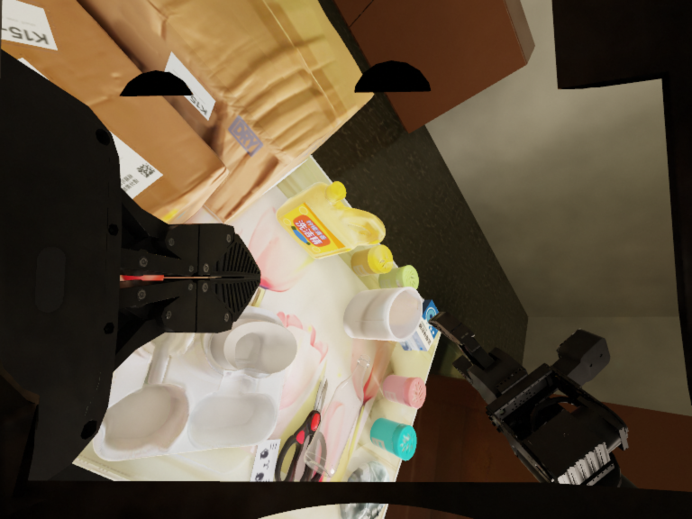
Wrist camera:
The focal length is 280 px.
length estimate for the white container near (387, 317): 0.165 meters
breadth of the yellow detergent bottle near (314, 217): 0.138 meters
real distance the white container near (387, 317) to the teal cylindrical container near (379, 432): 0.270 meters
the clear bottle near (315, 458) width estimate: 0.056 meters
the clear bottle near (315, 458) depth value: 0.456 meters
closer: the teal cylindrical container near (379, 432) or the white container near (387, 317): the white container
